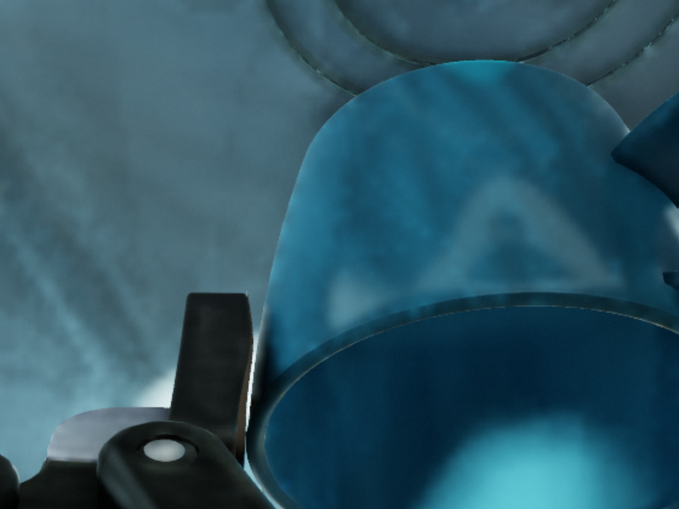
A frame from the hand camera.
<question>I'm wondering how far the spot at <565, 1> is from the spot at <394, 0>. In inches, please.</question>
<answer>0.9 inches</answer>
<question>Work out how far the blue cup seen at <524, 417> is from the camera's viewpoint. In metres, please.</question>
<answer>0.188 metres</answer>
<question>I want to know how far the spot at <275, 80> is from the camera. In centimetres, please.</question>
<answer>19.1 centimetres</answer>
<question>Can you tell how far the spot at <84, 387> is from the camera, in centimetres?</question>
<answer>23.0 centimetres</answer>
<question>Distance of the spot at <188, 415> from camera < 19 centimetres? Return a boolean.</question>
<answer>true</answer>
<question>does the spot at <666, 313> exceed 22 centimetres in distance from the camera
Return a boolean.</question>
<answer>false</answer>
